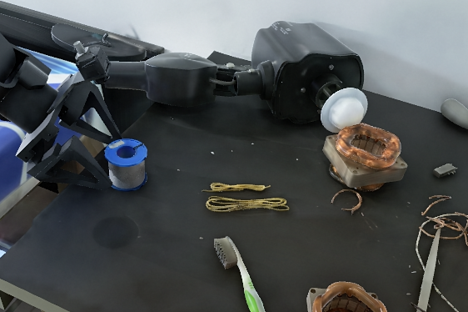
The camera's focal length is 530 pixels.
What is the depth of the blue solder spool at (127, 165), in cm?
63.2
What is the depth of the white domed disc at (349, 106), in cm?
65.7
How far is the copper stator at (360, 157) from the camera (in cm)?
62.2
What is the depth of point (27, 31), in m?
1.01
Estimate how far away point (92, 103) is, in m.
0.63
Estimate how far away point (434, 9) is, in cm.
72.9
